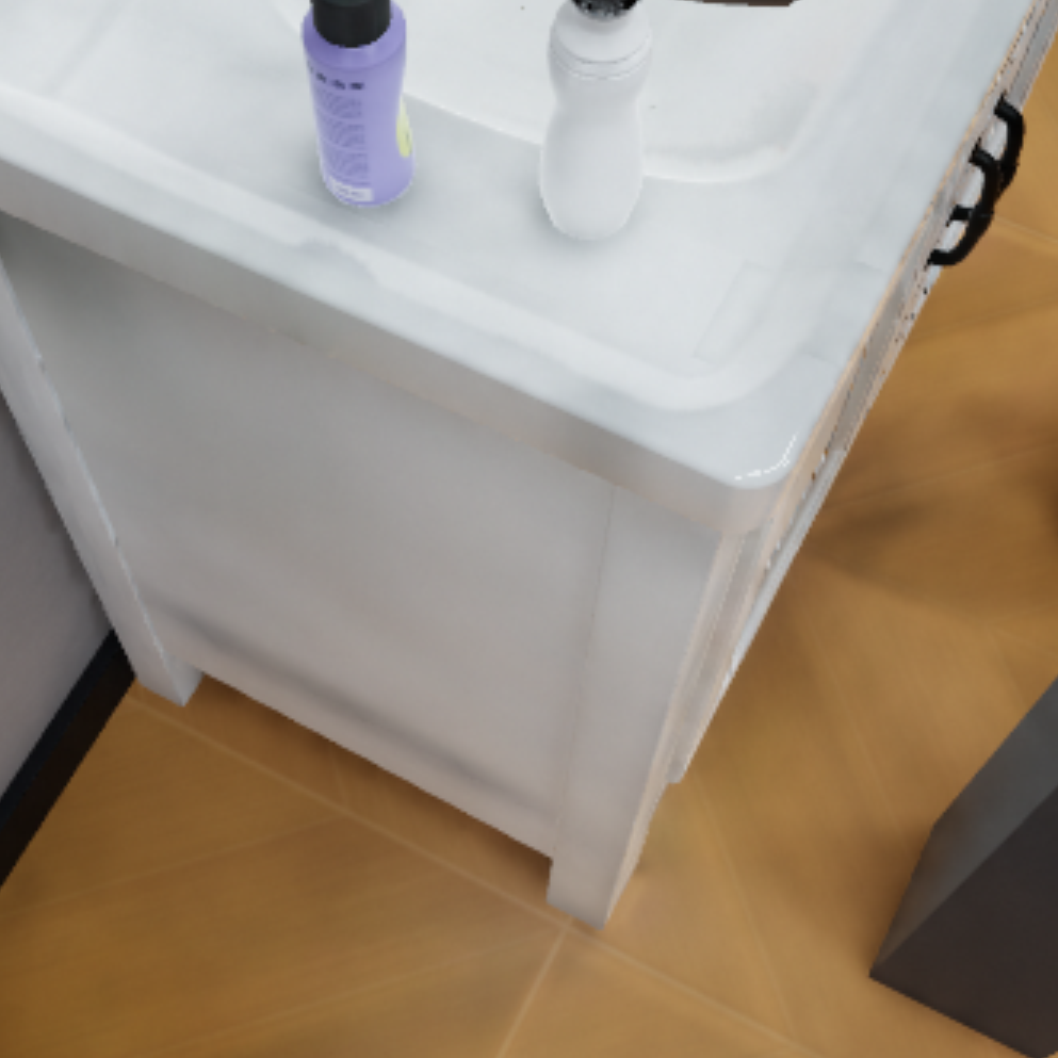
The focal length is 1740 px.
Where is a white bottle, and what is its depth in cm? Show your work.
Pixel: (583, 180)
Endpoints: (550, 117), (641, 123)
Size in the image = sqrt((641 - 550)^2 + (123 - 117)^2) = 91 px
Actual size ≈ 3.7 cm
Depth = focal length * actual size / size in the image = 1740 * 3.7 / 91 = 70.7 cm
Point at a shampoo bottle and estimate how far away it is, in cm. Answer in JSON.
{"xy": [372, 129], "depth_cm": 72.1}
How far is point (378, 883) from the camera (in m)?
1.414
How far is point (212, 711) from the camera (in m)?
1.479
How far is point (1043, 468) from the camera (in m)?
1.553
